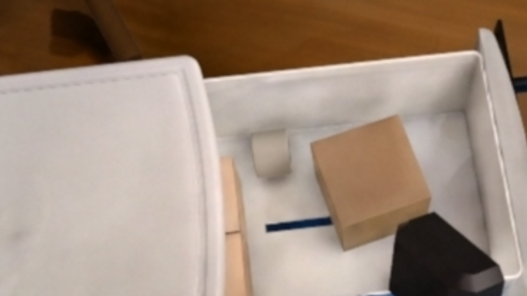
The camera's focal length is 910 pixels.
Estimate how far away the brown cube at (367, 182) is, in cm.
60.4
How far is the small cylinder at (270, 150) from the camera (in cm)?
60.0
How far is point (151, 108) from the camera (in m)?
0.521
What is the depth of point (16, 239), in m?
0.495
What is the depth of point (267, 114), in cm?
59.7
